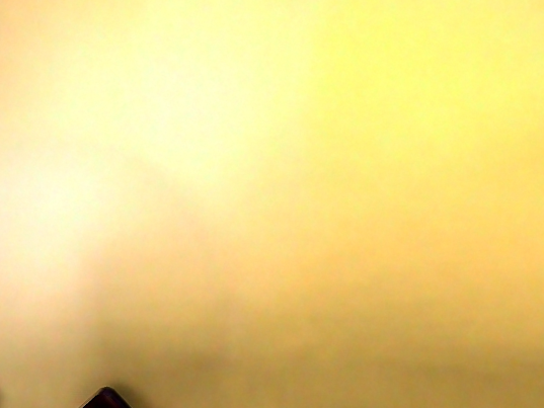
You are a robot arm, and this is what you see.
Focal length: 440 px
The z-distance from the camera to the spot at pixel 77,233 is 138 millimetres.
Looking through the camera, the spot at pixel 290,172 is about 144 millimetres away.
A string stretched from the spot at pixel 290,172 to the spot at pixel 31,217 would measure 84 millimetres.
The Euclidean distance from the spot at pixel 487,327 to the spot at pixel 428,90 measures 79 millimetres.
Straight-line distance, the spot at pixel 134,57 to the spot at pixel 77,233: 59 millimetres.
The distance between the camera and the spot at pixel 134,57 comes out to 136 millimetres.
Measured from the camera, the spot at pixel 428,90 is 147 millimetres away.
